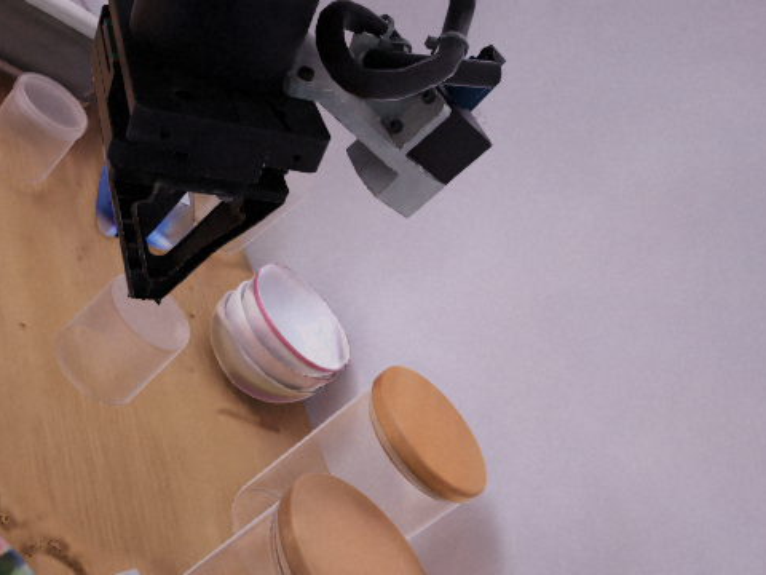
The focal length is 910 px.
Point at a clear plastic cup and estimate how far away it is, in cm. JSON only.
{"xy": [21, 136], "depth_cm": 70.8}
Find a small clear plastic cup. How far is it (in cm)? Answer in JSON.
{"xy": [125, 336], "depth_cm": 60.3}
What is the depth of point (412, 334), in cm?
77.4
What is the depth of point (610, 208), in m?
0.682
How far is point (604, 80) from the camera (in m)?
0.719
